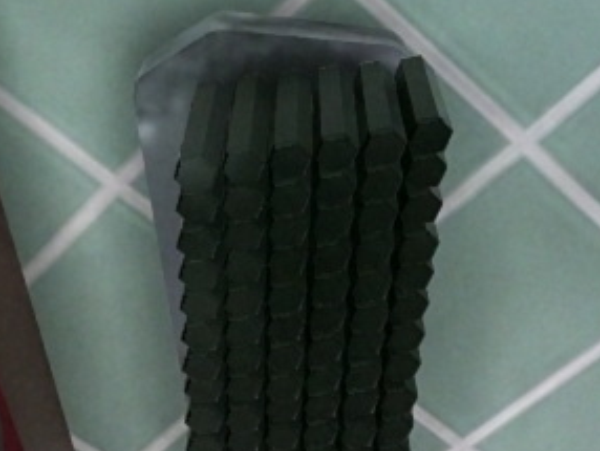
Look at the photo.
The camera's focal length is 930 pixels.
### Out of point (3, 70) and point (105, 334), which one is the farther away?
point (105, 334)

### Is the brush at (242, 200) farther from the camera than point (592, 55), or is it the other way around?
point (592, 55)

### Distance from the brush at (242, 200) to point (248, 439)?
3.5 cm

